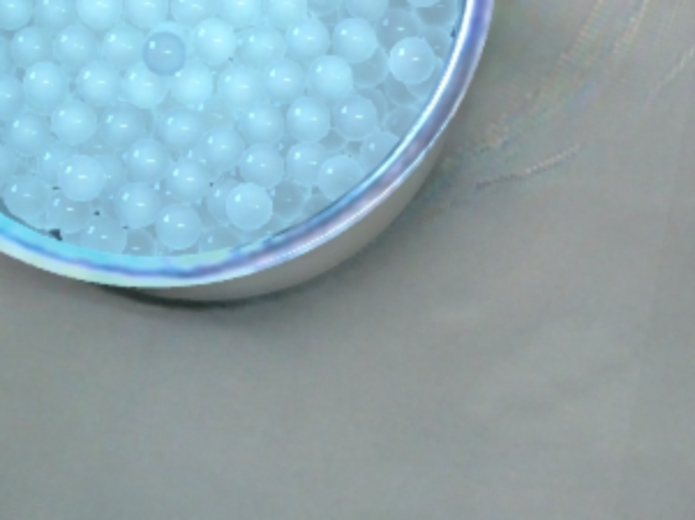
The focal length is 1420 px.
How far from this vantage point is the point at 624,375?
307 mm

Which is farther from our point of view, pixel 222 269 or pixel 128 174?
pixel 128 174

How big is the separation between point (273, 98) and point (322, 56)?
0.50 inches

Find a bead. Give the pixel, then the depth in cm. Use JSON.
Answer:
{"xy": [79, 183], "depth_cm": 27.6}

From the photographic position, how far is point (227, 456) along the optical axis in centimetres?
31.1

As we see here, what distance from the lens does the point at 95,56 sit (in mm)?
292

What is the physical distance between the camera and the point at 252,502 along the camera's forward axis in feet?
1.013

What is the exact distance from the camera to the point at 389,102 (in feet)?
0.969

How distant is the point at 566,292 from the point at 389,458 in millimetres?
53

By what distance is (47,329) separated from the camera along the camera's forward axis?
0.319 metres

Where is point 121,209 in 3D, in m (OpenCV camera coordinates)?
(-0.045, -0.010, 0.282)

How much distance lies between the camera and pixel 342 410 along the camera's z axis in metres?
0.311

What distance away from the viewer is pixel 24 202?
0.935ft

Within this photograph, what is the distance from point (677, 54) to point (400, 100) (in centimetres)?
7.1

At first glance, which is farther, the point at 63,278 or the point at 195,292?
the point at 63,278

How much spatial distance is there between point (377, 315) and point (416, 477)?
0.037 metres

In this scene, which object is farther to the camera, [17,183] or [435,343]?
[435,343]

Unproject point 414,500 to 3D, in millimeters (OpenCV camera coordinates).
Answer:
(14, 52, 306)
